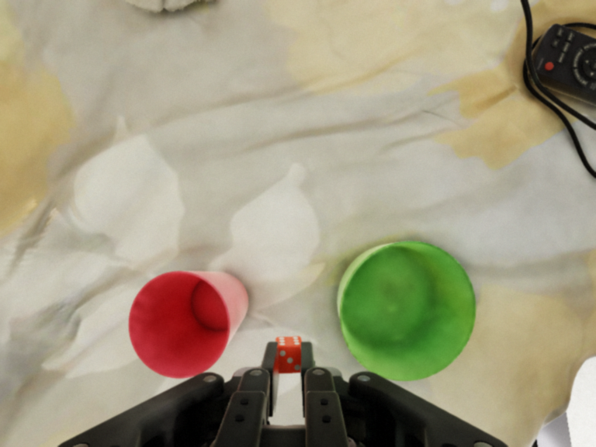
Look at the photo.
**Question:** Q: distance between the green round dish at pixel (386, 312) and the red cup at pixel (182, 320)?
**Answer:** 19.5 centimeters.

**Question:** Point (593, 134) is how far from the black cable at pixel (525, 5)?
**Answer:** 17.1 centimeters.

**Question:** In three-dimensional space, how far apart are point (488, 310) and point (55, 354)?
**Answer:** 43.2 centimeters.

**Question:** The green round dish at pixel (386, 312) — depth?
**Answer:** 30.5 centimeters.

